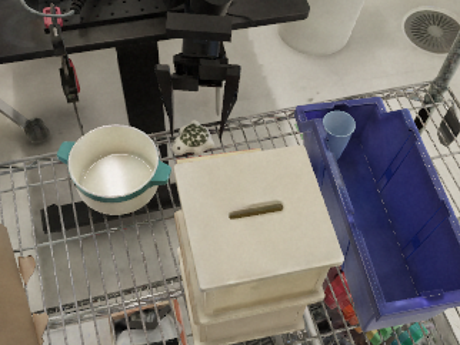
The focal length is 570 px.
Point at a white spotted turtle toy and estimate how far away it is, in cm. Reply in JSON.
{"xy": [193, 136], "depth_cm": 87.5}
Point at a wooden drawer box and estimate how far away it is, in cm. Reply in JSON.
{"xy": [236, 263], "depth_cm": 56.0}
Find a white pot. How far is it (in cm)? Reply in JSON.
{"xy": [109, 168], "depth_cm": 86.0}
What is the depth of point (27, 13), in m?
0.958
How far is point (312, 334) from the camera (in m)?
1.224
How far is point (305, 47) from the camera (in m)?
1.973
